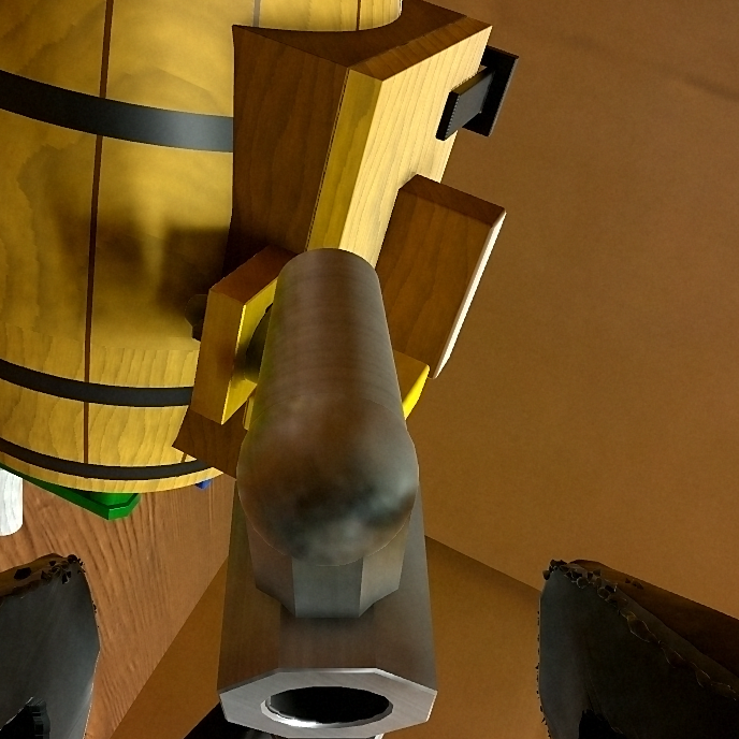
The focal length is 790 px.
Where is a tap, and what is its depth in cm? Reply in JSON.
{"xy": [320, 413], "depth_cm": 6.1}
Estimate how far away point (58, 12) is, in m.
0.141
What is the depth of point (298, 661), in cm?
7.0
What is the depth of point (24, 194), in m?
0.159
